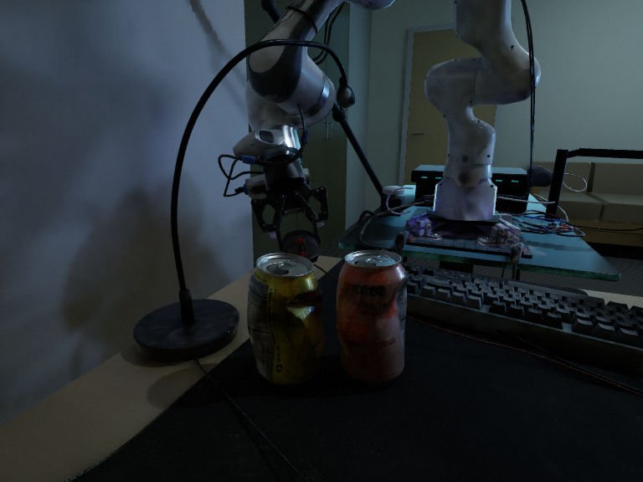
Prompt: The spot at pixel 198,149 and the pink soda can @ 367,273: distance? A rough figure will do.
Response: Approx. 0.79 m

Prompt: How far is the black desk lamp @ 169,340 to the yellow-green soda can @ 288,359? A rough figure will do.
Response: Approx. 0.15 m

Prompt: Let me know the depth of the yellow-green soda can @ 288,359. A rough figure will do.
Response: Approx. 0.32 m

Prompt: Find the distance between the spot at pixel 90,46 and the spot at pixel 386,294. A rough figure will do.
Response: Approx. 0.72 m

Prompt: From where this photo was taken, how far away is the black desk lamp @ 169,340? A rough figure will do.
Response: Approx. 0.39 m

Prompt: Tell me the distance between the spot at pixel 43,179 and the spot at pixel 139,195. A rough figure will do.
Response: Approx. 0.20 m

